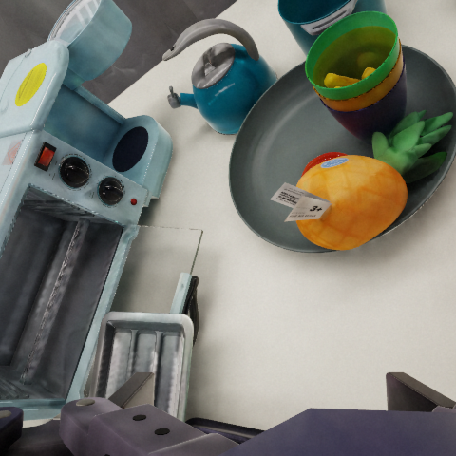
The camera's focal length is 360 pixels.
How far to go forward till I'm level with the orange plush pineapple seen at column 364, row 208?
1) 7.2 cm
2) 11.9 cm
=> 2
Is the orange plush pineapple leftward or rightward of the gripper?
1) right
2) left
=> 1
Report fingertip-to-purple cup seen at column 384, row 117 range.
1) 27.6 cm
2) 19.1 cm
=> 1
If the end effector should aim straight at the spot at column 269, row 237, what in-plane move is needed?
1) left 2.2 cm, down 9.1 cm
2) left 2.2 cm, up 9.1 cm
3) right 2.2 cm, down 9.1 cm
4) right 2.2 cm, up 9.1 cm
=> 4
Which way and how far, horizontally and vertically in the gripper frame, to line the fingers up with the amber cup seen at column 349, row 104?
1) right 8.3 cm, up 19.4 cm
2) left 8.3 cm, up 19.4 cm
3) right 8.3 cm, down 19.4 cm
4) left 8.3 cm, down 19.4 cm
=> 1
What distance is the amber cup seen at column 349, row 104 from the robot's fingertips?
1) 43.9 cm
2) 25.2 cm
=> 2
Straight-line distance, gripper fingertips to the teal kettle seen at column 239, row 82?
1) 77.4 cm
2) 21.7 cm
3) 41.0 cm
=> 3
